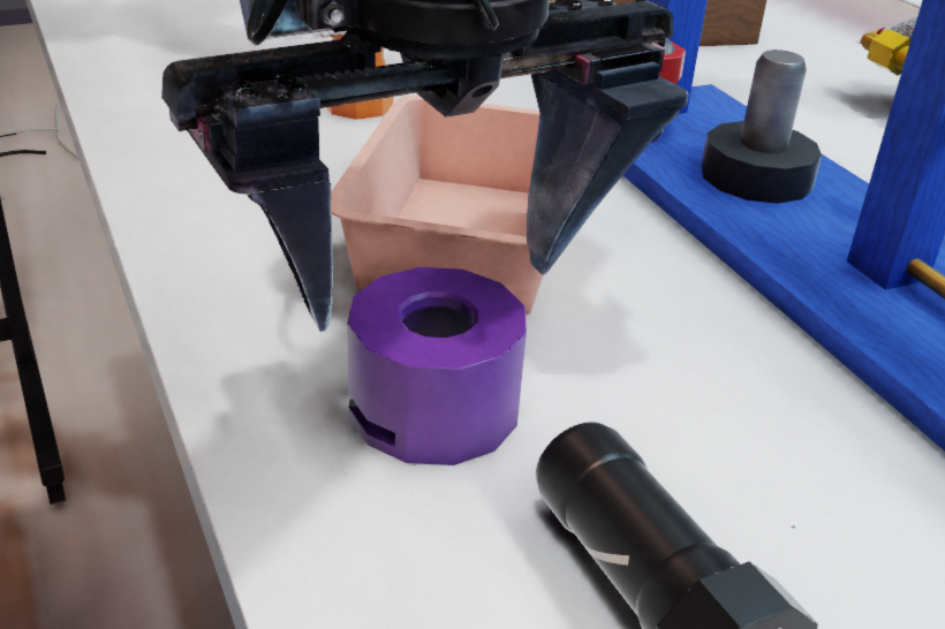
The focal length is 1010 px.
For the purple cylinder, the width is 0.063 m.
